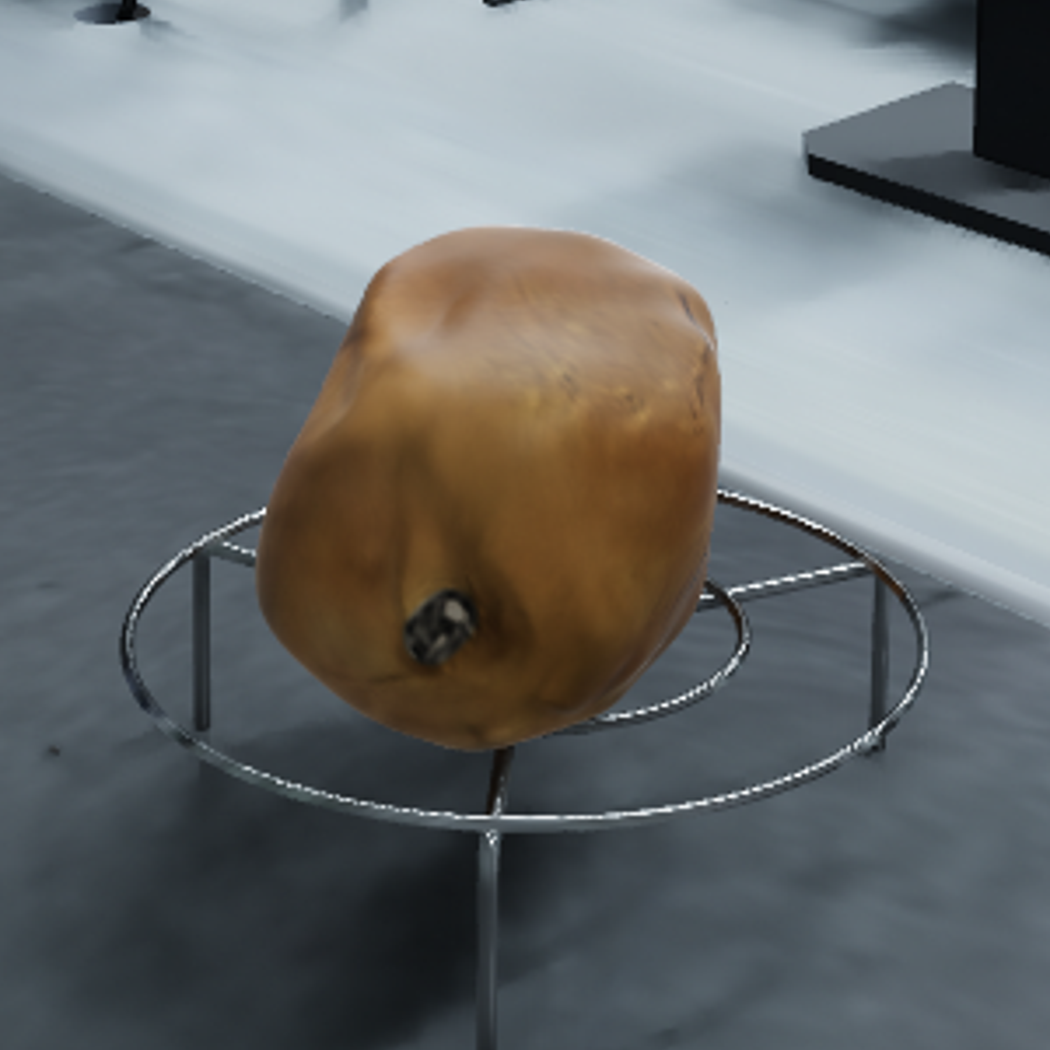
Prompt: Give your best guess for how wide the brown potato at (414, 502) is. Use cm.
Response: 5.5 cm

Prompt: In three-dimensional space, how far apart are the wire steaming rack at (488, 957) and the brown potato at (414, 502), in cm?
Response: Best guess: 5.6 cm.

